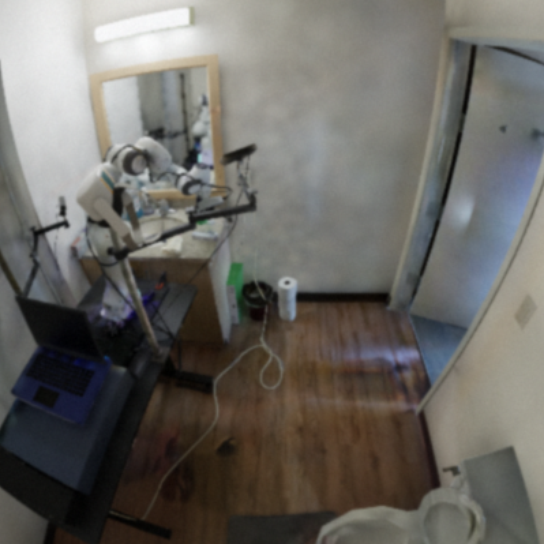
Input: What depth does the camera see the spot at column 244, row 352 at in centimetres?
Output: 215cm
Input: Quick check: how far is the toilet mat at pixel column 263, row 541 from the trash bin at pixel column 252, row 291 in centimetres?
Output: 172cm
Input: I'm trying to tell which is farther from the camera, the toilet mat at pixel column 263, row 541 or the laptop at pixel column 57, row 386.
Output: the toilet mat
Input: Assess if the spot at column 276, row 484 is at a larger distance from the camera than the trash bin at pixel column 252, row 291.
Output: no
